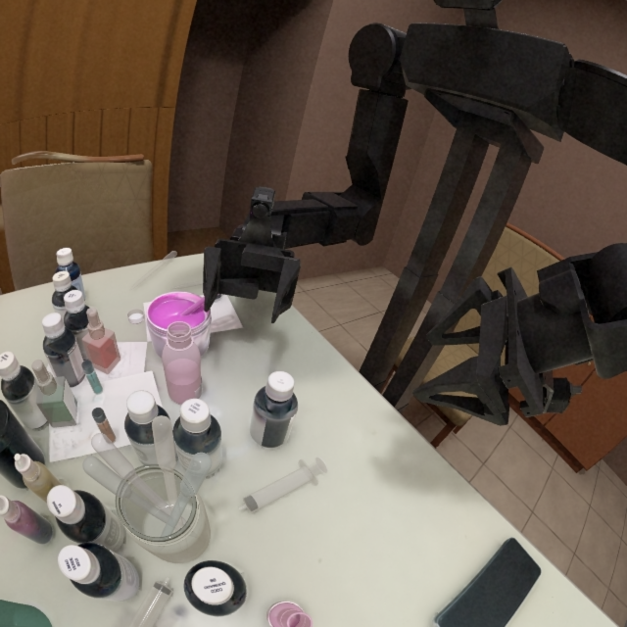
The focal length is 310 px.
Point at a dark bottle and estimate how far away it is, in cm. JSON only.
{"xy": [264, 419], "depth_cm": 31.0}
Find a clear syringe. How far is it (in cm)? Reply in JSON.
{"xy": [161, 591], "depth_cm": 17.2}
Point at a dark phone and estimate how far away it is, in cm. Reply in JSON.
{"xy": [478, 606], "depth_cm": 19.7}
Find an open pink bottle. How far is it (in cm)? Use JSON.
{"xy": [182, 390], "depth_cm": 34.2}
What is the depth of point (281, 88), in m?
1.66
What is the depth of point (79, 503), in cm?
15.8
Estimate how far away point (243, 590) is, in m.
0.16
